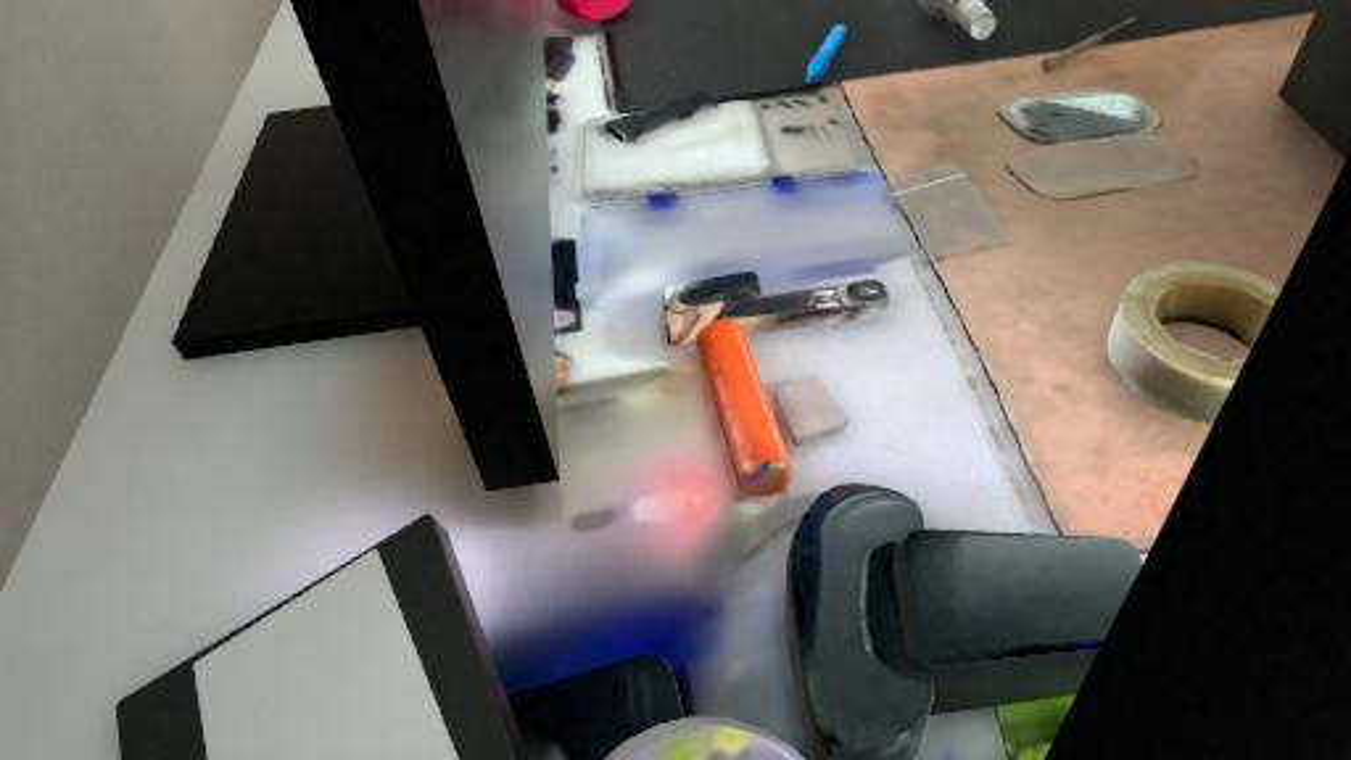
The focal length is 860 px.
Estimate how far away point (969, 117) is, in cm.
41.1
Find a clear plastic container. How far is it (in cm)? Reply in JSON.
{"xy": [1093, 167], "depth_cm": 37.1}
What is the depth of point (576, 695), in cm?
21.5
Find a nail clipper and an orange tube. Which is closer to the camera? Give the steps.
Nail clipper: at (703, 296), depth ≈ 32.6 cm
Orange tube: at (737, 381), depth ≈ 28.5 cm
Depths: 28.5 < 32.6
Answer: orange tube
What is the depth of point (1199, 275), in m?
0.29
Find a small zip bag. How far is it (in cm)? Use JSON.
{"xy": [943, 191], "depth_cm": 37.0}
